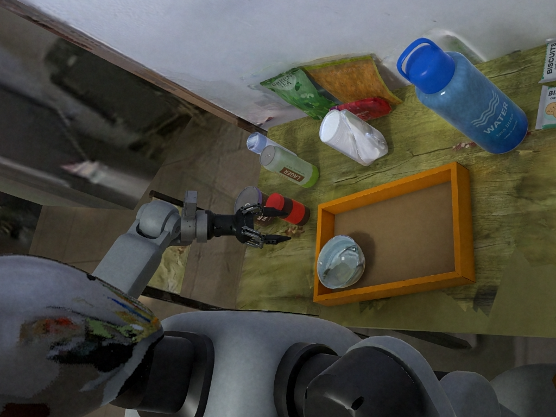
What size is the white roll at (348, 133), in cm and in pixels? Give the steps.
Physical size ≈ 16.5 cm
Endpoints: (323, 119), (384, 154)
Size in the image = √((384 - 323)² + (154 - 119)²) = 70 px
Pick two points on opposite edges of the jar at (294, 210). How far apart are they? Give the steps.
Physical size ≈ 5.6 cm
Endpoints: (290, 222), (298, 202)
Size in the image = √((298 - 290)² + (222 - 202)²) = 22 px
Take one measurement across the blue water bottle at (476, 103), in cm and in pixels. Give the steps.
Physical size ≈ 10.1 cm
Endpoints: (456, 128), (493, 84)
Size in the image = √((493 - 456)² + (128 - 84)²) = 57 px
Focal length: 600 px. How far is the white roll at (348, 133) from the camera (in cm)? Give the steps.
Distance = focal length · physical size / size in the image = 600 · 16.5 / 70 = 141.4 cm
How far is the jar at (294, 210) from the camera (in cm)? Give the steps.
Distance = focal length · physical size / size in the image = 600 · 5.6 / 22 = 152.7 cm
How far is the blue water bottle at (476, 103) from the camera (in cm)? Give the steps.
Distance = focal length · physical size / size in the image = 600 · 10.1 / 57 = 106.3 cm
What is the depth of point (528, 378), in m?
1.488
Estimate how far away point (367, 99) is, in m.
1.421
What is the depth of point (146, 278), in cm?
128.8
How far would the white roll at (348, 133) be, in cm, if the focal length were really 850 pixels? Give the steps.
Distance = focal length · physical size / size in the image = 850 · 16.5 / 70 = 200.4 cm
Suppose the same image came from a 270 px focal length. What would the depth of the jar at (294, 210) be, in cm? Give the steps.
Distance = focal length · physical size / size in the image = 270 · 5.6 / 22 = 68.7 cm
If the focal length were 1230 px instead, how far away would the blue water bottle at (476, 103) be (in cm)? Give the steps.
Distance = focal length · physical size / size in the image = 1230 · 10.1 / 57 = 217.9 cm
